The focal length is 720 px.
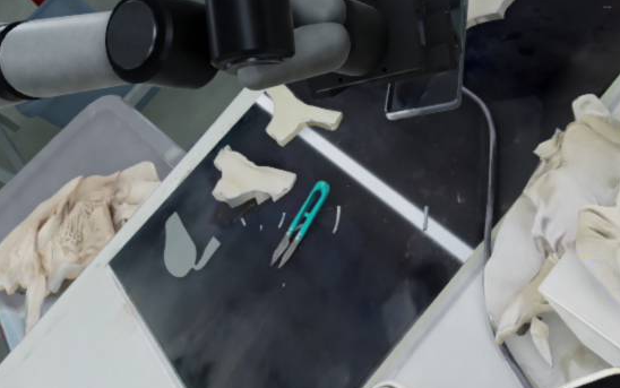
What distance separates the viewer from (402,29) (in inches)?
21.12

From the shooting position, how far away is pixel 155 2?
1.545 feet

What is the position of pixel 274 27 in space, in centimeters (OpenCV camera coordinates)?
(-2.3, -11.0, 47.0)

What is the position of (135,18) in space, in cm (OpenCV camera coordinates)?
(-11.3, -11.6, 47.6)

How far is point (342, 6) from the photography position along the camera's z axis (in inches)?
19.83

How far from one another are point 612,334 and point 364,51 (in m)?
0.254

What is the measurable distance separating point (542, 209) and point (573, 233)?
39mm

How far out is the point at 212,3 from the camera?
0.476 m

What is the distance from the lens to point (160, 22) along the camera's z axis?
46.9cm

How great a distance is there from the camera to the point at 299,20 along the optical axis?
0.499 m

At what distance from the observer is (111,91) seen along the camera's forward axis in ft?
8.011

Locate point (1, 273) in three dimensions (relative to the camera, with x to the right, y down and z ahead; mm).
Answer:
(-484, 118, 1225)

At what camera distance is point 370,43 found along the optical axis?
521 millimetres

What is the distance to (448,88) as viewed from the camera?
24.60 inches
